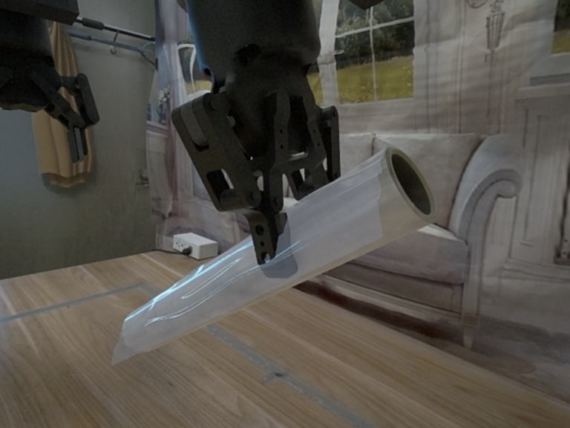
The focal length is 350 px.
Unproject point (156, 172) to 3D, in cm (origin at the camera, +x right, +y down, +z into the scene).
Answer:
(-40.5, -13.0, 110.1)

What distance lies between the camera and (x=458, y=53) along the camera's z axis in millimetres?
568

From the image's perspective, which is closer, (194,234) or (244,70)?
(244,70)

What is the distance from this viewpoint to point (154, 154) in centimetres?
108.2

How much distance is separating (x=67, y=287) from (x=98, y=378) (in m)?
0.372

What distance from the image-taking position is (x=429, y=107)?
620 mm

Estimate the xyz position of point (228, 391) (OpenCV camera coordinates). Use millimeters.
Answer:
(-81, 254, 500)

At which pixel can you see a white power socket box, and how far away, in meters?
(190, 249), 1.043 meters

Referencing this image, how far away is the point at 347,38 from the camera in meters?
0.672

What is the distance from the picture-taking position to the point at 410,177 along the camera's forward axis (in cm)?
19.4

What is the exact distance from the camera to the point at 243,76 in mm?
184

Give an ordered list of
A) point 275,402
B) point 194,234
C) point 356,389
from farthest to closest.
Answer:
1. point 194,234
2. point 356,389
3. point 275,402

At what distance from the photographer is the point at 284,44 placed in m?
0.185

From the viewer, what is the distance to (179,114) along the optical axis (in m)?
0.169

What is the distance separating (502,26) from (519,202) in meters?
0.270

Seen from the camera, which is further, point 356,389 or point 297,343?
point 297,343

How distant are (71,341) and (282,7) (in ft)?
2.091

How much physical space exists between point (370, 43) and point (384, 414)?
24.10 inches
